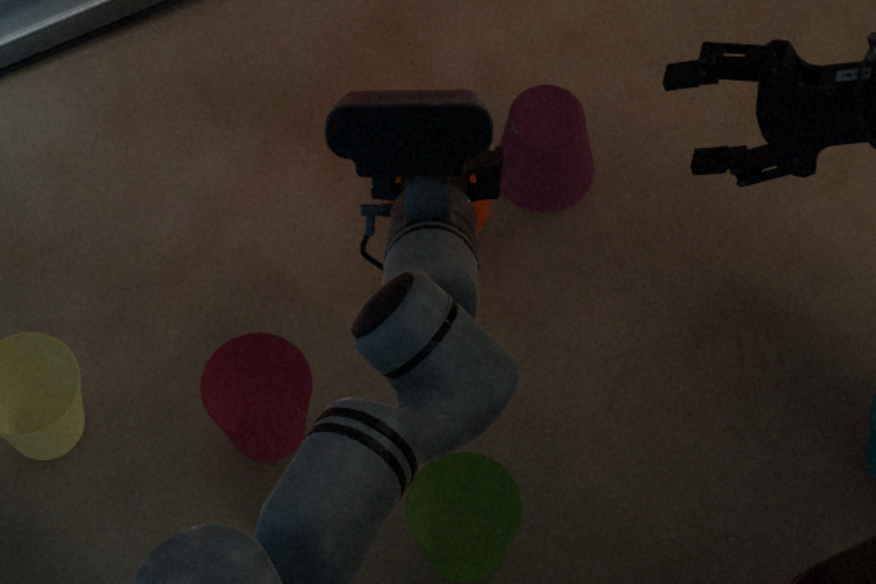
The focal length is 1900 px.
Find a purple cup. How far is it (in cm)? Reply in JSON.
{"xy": [556, 146], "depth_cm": 135.7}
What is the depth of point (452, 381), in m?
1.009
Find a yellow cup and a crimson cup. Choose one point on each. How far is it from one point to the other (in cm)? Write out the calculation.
Yellow cup: at (35, 386), depth ≈ 136.5 cm
Crimson cup: at (263, 416), depth ≈ 135.3 cm
Gap in the image plane ≈ 16.5 cm
Depth gap = 136.5 - 135.3 = 1.2 cm
Straight-line distance = √(gap in the image plane² + depth gap²) = √(16.5² + 1.2²) = 16.5 cm
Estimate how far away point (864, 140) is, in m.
1.127
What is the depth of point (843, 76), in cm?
111.5
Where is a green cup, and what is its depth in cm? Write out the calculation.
Location: (462, 498)
Opposite edges: (425, 552), (507, 471)
Size in pixels = √((507 - 425)² + (552 - 471)²) = 115 px
Physical size ≈ 7.8 cm
Distance = focal length × physical size / size in pixels = 1900 × 7.8 / 115 = 128.9 cm
